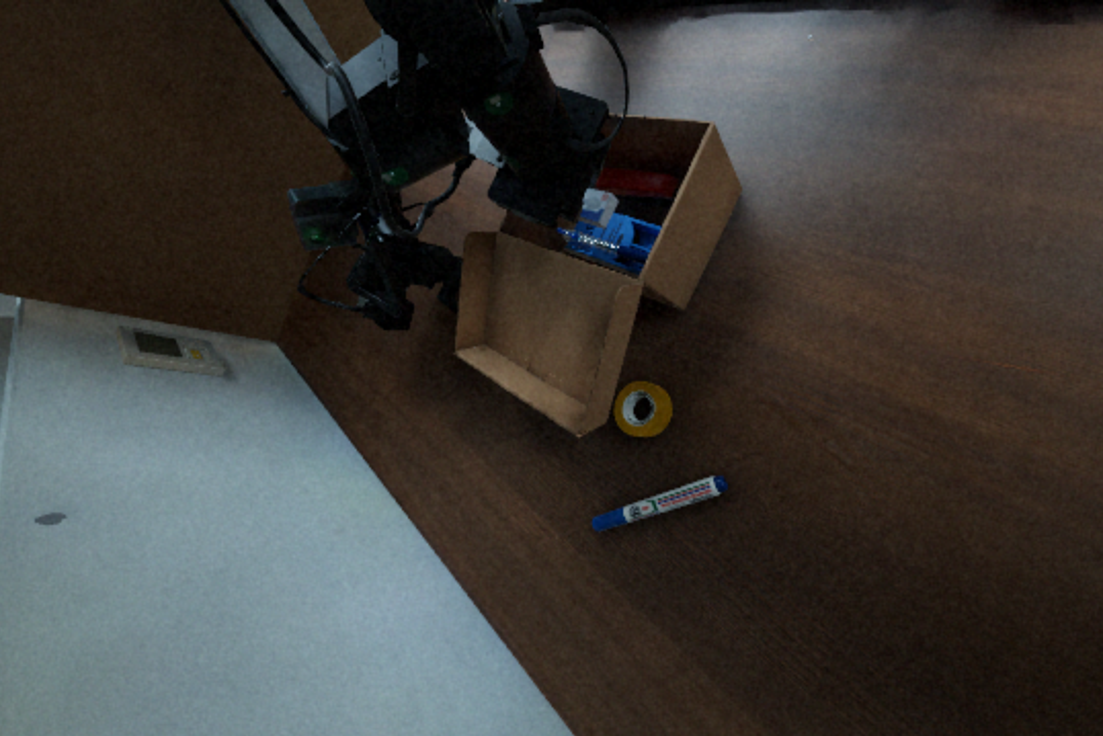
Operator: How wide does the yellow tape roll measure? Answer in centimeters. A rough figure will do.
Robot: Approximately 6cm.
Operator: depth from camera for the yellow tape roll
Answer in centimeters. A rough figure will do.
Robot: Approximately 43cm.
